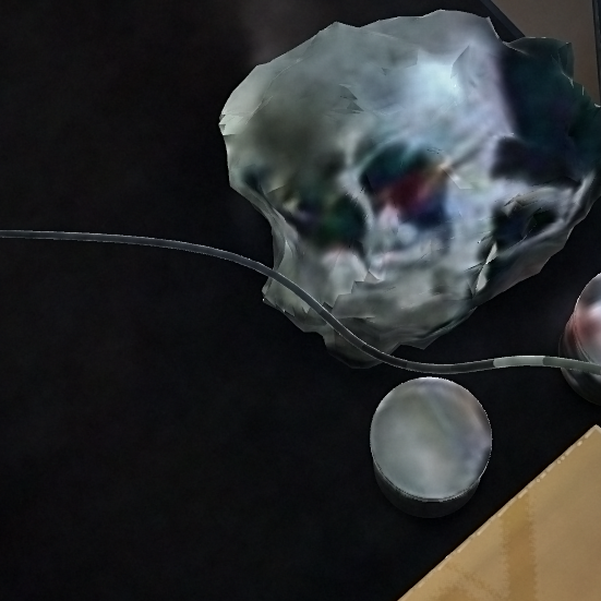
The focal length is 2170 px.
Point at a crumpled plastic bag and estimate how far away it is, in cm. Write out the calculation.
Position in the image: (479, 185)
Opposite edges: (272, 245), (573, 76)
Apparent size = √((573 - 272)² + (245 - 76)²) = 345 px
Real size ≈ 30.5 cm
Depth = focal length × real size / apparent size = 2170 × 30.5 / 345 = 191.8 cm
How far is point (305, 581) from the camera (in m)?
2.09
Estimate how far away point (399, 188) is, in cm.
186.5
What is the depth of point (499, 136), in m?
1.90
